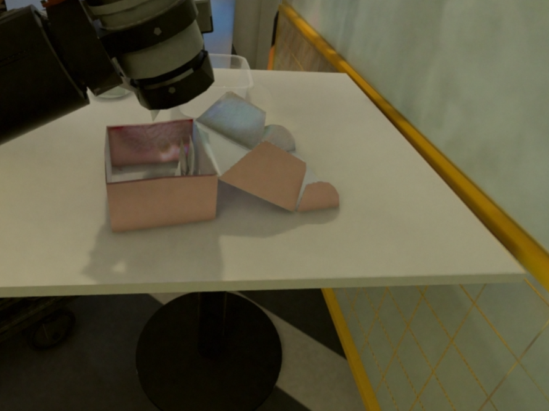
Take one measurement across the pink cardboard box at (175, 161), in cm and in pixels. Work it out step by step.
Physical size ~ 35.0 cm
Opposite edges: (105, 169), (295, 148)
Apparent size = sqrt((295 - 105)**2 + (169 - 148)**2) = 191 px
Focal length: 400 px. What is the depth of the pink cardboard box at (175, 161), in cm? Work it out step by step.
Depth = focal length * physical size / apparent size = 400 * 35.0 / 191 = 73.3 cm
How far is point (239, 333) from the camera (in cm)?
127.7
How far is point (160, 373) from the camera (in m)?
1.15
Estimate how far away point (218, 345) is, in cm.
117.6
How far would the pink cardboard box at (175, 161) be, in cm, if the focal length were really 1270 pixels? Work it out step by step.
Depth = focal length * physical size / apparent size = 1270 * 35.0 / 191 = 232.7 cm
